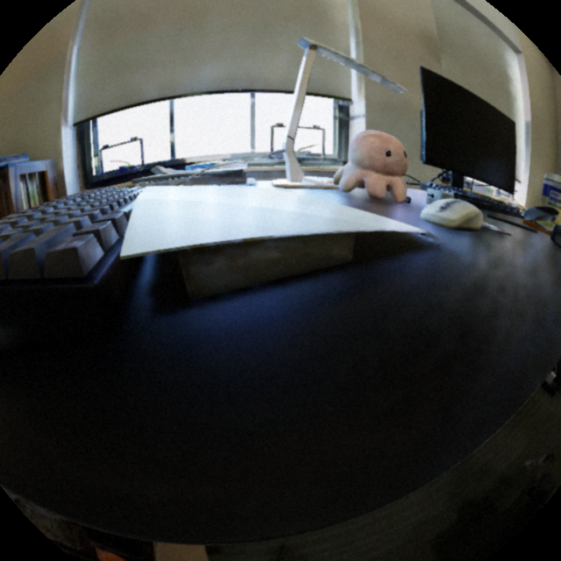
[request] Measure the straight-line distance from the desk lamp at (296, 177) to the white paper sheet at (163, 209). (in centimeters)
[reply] 48.7
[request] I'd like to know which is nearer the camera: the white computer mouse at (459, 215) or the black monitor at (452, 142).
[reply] white computer mouse
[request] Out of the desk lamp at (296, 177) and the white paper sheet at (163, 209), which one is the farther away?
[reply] desk lamp
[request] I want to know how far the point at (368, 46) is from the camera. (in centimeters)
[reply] 62.4
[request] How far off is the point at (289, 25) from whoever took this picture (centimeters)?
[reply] 59.1
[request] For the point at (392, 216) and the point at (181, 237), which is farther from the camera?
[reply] point at (392, 216)
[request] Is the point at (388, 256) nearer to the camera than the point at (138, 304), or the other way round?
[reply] point at (138, 304)
